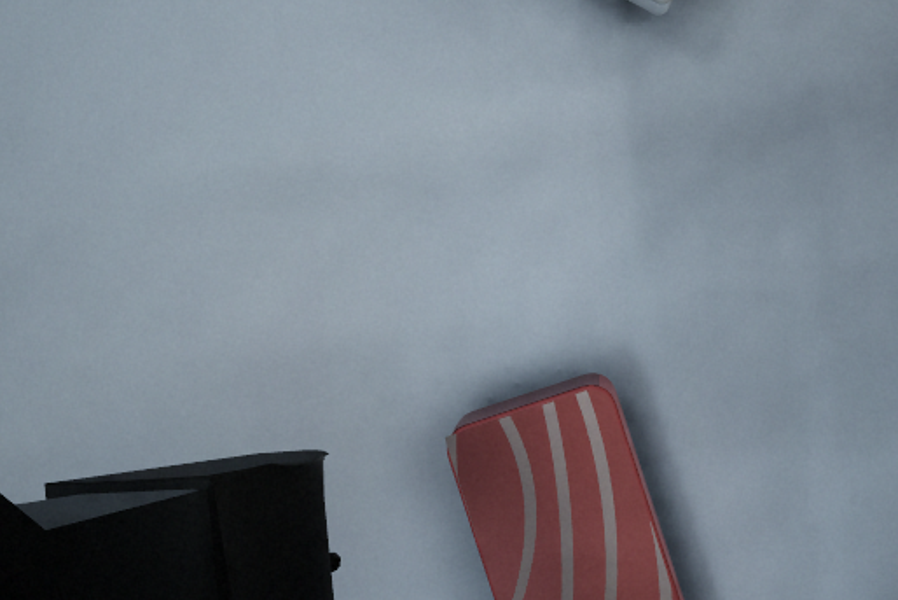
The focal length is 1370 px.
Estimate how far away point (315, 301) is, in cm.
21.7
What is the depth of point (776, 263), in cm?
21.6
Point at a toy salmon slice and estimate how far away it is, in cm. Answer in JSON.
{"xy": [531, 466], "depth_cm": 20.4}
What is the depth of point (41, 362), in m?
0.22
